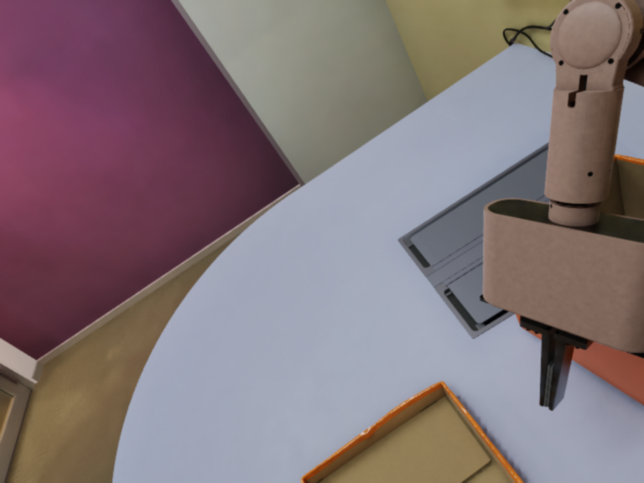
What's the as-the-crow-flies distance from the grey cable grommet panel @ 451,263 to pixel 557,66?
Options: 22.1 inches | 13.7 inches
22.1 inches
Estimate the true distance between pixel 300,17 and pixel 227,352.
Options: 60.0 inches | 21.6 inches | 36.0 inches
60.0 inches
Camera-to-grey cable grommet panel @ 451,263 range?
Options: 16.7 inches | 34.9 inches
34.9 inches
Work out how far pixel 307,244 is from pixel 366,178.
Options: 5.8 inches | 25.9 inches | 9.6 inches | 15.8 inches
9.6 inches
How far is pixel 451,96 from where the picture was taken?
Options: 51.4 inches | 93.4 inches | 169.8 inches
51.4 inches
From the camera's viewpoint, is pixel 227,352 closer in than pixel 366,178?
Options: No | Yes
Yes
